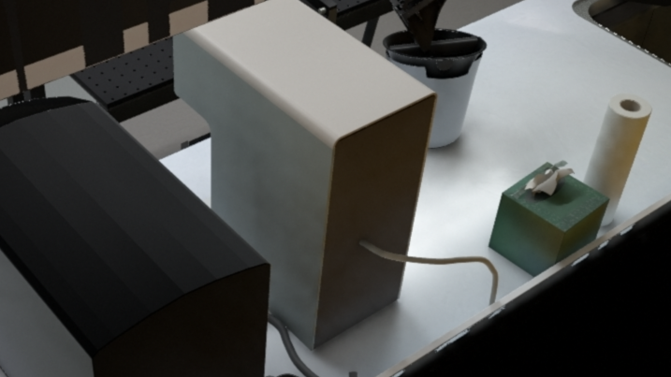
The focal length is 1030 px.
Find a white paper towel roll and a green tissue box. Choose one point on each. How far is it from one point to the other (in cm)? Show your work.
White paper towel roll: pixel (610, 176), depth ≈ 160.6 cm
Green tissue box: pixel (547, 203), depth ≈ 154.3 cm
Offset in the image plane ≈ 12.6 cm
Depth offset = 160.6 - 154.3 = 6.3 cm
Total distance = √(offset in the image plane² + depth offset²) = √(12.6² + 6.3²) = 14.1 cm
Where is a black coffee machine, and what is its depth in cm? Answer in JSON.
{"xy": [93, 350], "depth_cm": 105.3}
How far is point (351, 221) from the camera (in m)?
1.328
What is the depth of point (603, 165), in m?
1.600
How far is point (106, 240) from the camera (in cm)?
114.4
